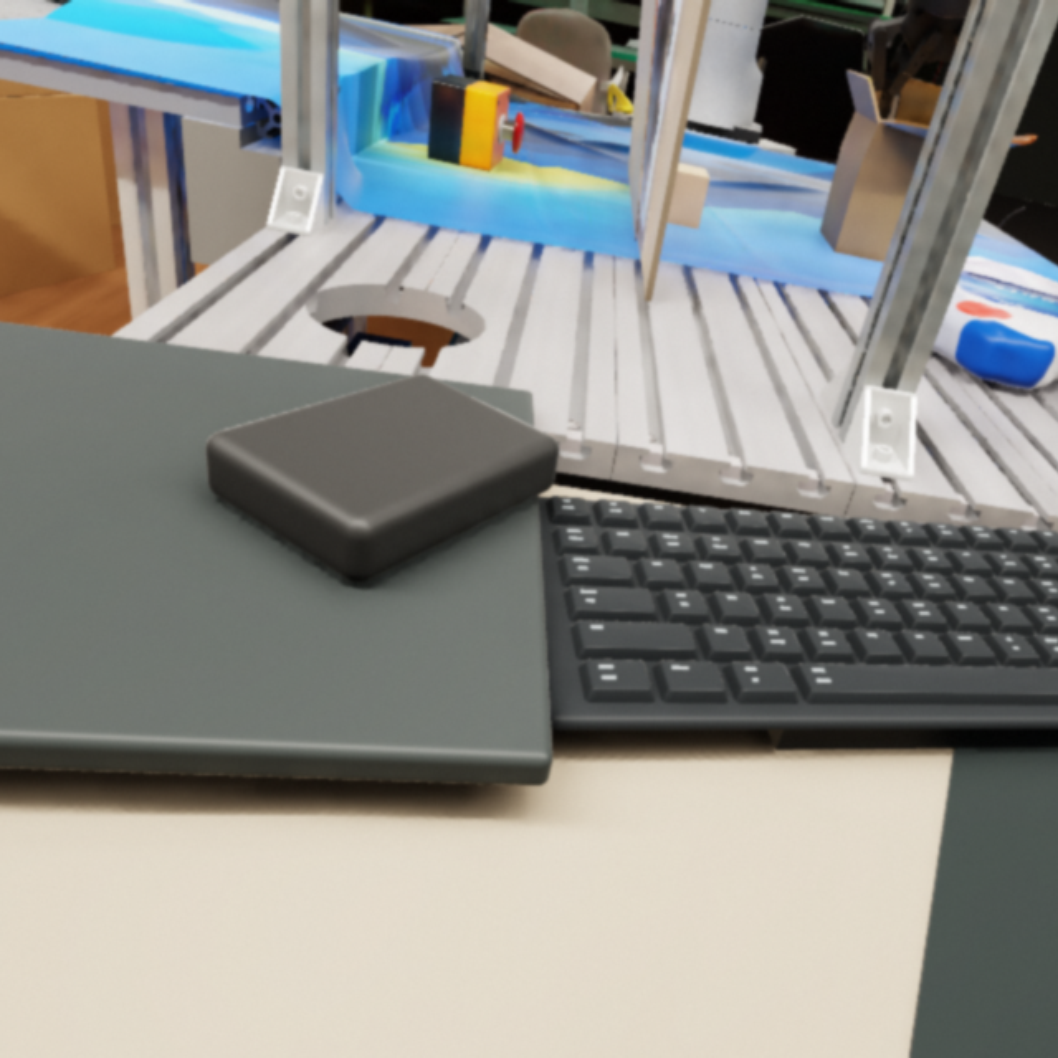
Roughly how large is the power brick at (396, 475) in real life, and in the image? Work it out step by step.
Real span: about 10.5 cm
Edges: (253, 517), (546, 433)
Span in pixels = sqrt((546 - 253)^2 + (517 - 433)^2) = 305 px
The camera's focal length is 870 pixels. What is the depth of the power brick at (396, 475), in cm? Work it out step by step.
Distance = focal length * real span / span in pixels = 870 * 10.5 / 305 = 30.0 cm
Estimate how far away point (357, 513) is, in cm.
25.9
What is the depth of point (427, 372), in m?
0.471
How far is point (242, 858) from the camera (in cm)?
21.4
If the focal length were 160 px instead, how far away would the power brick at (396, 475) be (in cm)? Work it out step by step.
Distance = focal length * real span / span in pixels = 160 * 10.5 / 305 = 5.5 cm
